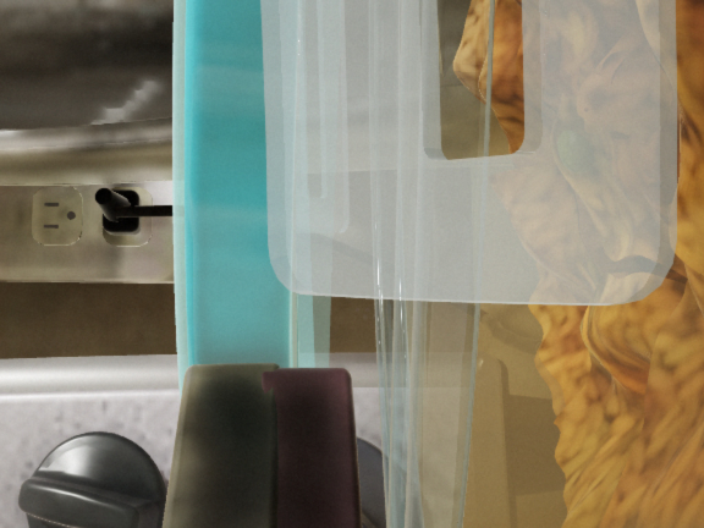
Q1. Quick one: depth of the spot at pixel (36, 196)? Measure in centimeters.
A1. Roughly 61.1 cm.

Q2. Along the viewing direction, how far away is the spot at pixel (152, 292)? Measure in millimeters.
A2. Roughly 615 mm.

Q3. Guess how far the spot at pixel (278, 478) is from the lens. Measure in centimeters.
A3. Roughly 7.4 cm.

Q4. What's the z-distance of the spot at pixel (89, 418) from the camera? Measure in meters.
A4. Roughly 0.294 m.

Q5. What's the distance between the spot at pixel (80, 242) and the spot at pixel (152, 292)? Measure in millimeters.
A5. Roughly 48 mm.

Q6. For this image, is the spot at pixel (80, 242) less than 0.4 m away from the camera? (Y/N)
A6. N.

